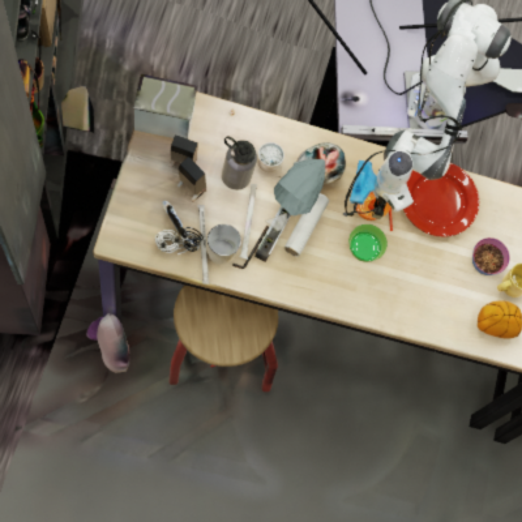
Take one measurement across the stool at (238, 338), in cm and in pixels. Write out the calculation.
Real span: about 30.2 cm
Opposite edges: (177, 334), (272, 341)
Span in the image = sqrt((272 - 177)^2 + (341 - 334)^2) = 95 px
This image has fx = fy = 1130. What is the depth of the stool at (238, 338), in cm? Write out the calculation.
Distance = focal length * real span / span in the image = 1130 * 30.2 / 95 = 359.2 cm
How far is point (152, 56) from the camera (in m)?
4.59
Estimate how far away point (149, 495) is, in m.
4.08
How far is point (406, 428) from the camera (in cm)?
434.9
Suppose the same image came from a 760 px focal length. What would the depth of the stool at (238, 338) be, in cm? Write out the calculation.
Distance = focal length * real span / span in the image = 760 * 30.2 / 95 = 241.6 cm
